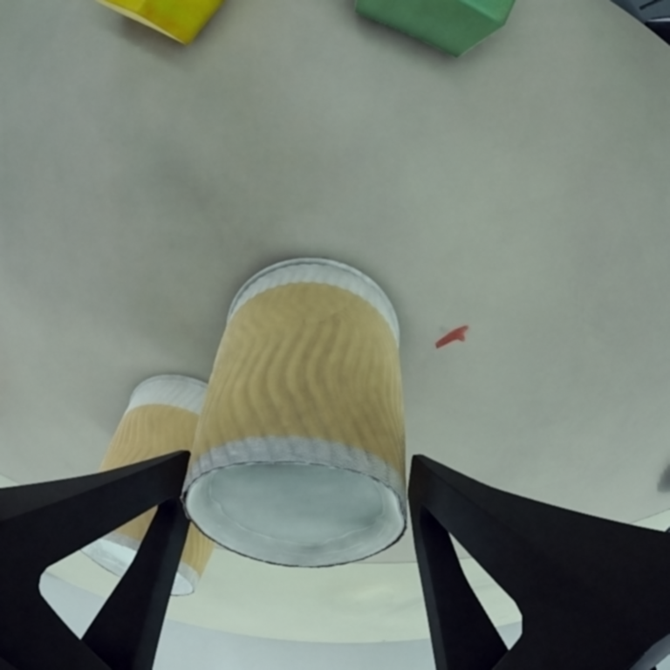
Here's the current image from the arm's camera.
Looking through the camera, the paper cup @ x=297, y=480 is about 2.7 inches away.
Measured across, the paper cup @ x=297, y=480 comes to 2.0 inches.
